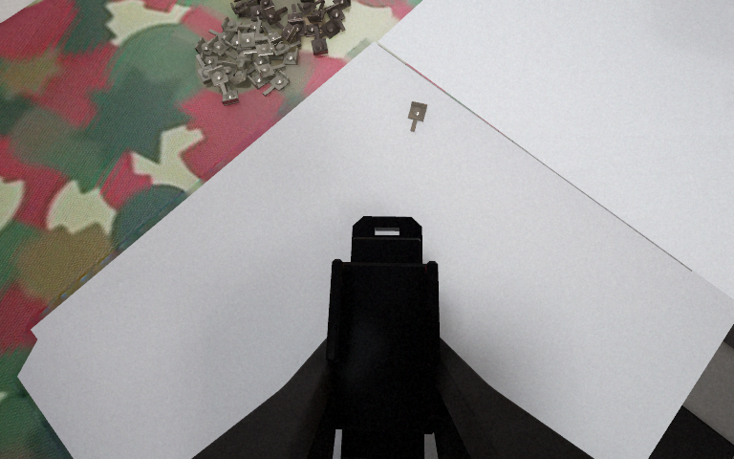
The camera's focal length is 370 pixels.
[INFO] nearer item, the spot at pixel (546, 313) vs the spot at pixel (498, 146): the spot at pixel (546, 313)
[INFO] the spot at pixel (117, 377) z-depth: 149 millimeters
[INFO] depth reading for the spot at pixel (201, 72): 193 millimeters
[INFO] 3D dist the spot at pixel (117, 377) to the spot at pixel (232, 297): 54 millimeters
